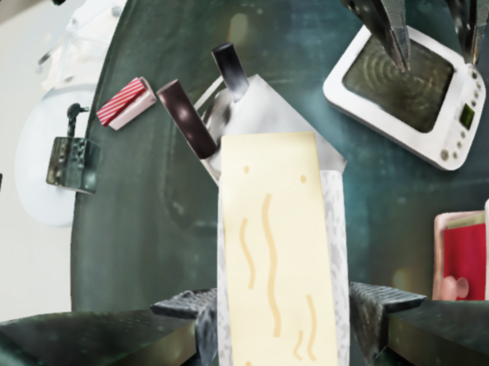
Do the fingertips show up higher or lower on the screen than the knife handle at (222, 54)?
lower
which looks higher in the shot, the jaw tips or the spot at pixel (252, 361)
the jaw tips
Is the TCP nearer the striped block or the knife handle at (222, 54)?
the knife handle
